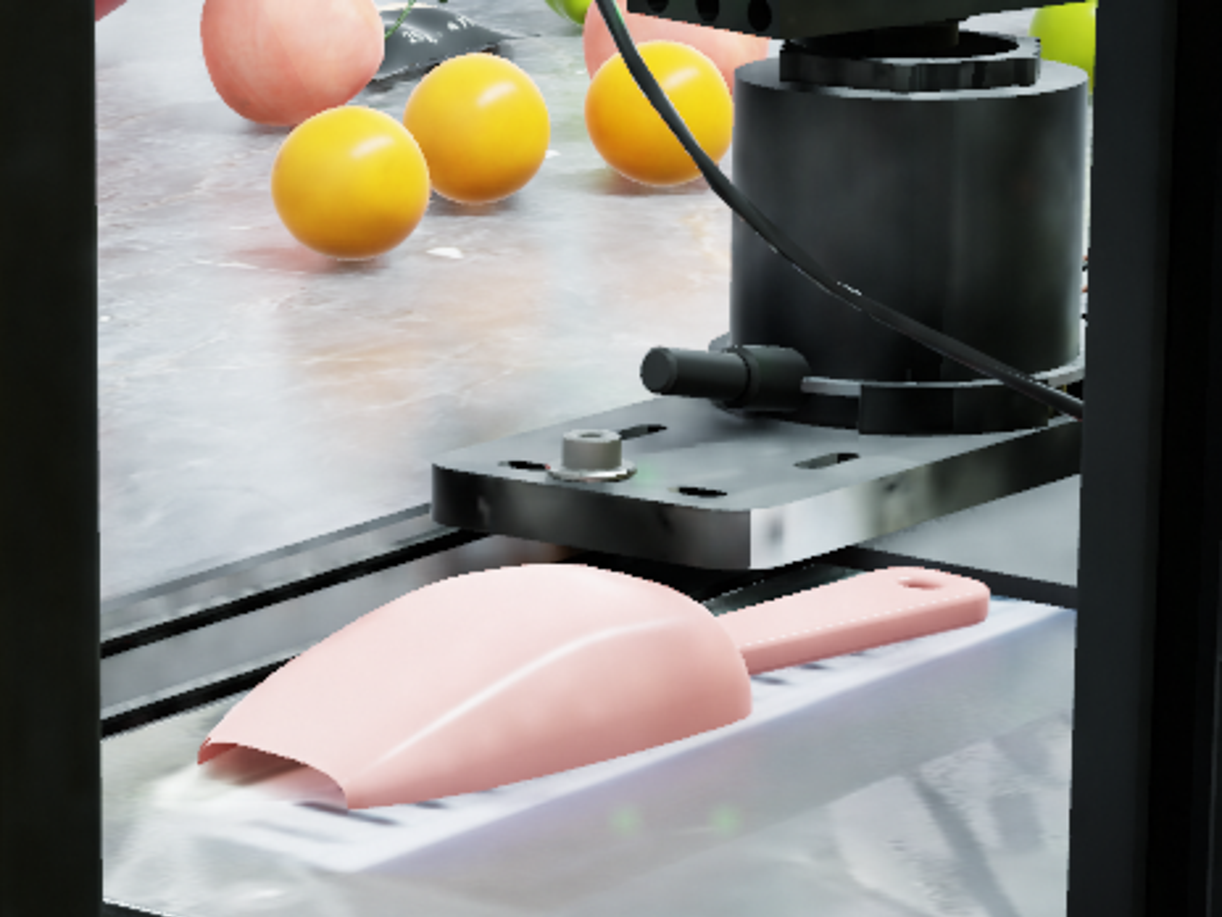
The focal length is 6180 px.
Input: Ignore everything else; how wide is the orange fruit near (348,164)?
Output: 3.3 centimeters
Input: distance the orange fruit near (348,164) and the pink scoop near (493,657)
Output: 38.7 centimeters
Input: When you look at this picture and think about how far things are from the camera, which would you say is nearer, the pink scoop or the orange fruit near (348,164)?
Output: the pink scoop
